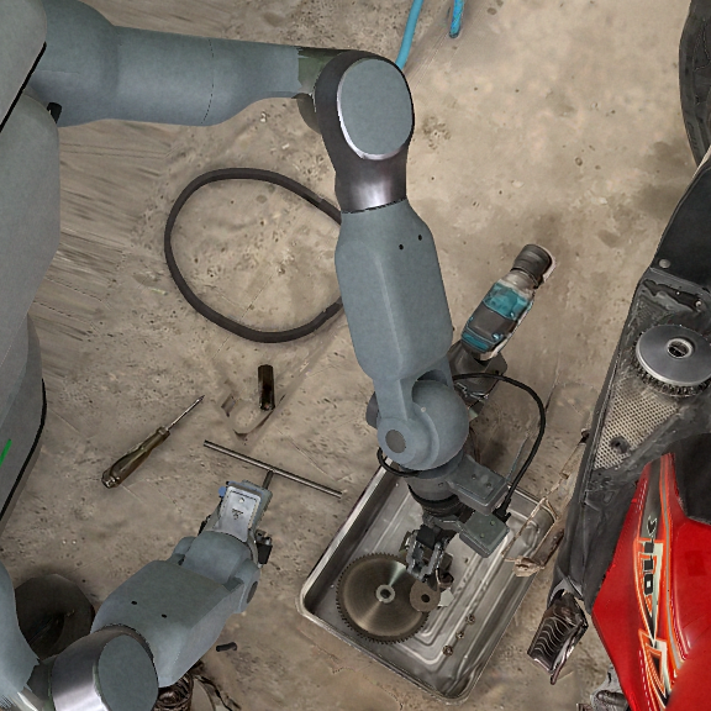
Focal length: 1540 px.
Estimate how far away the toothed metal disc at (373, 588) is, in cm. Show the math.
Physical span ≈ 12.1 cm
Opposite edges: (359, 559), (400, 641)
Span in the image = √((400 - 359)² + (641 - 559)²) = 92 px
Distance from the camera = focal length × physical span / span in the image = 1540 × 12.1 / 92 = 202.5 cm
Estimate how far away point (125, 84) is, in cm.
145.2
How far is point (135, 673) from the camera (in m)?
1.385
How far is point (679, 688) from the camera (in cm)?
127.1
